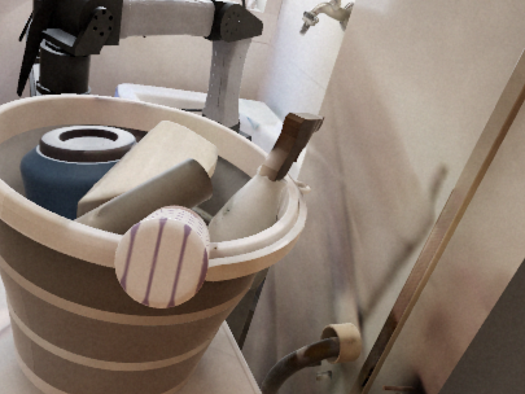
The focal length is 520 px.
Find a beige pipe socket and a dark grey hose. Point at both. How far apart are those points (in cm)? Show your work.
Beige pipe socket: pixel (351, 347), depth ≈ 65.9 cm
Dark grey hose: pixel (311, 351), depth ≈ 66.3 cm
Difference in the image plane ≈ 5.1 cm
Depth difference = 66.3 - 65.9 = 0.4 cm
Total distance = √(difference in the image plane² + depth difference²) = √(5.1² + 0.4²) = 5.1 cm
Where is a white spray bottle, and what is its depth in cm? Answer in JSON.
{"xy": [270, 184], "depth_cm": 51.9}
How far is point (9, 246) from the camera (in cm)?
42.3
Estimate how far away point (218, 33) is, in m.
0.852
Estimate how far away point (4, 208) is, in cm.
38.4
